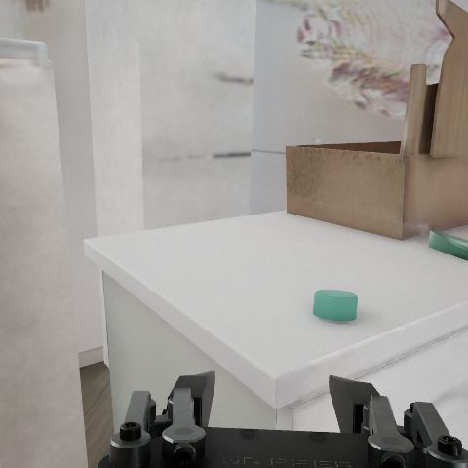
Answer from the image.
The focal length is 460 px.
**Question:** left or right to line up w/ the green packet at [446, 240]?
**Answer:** For the green packet at [446, 240], it's right.

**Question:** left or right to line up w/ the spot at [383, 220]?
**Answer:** For the spot at [383, 220], it's right.

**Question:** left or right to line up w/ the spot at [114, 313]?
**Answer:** For the spot at [114, 313], it's left.

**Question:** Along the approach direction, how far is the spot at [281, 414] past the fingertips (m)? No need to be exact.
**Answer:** I'd say 0.10 meters.

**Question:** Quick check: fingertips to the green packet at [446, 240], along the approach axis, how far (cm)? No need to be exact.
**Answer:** The green packet at [446, 240] is 34 centimeters ahead.

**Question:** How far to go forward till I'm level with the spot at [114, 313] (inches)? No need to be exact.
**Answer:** Around 15 inches to go.

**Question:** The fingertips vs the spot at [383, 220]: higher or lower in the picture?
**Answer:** The fingertips are lower in the picture.

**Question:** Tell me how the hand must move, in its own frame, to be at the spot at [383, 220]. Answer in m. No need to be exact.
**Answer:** Move the gripper 0.16 meters right, 0.10 meters up and 0.40 meters forward.

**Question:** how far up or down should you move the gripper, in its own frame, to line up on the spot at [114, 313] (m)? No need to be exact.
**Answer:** Shift 0.03 meters down.

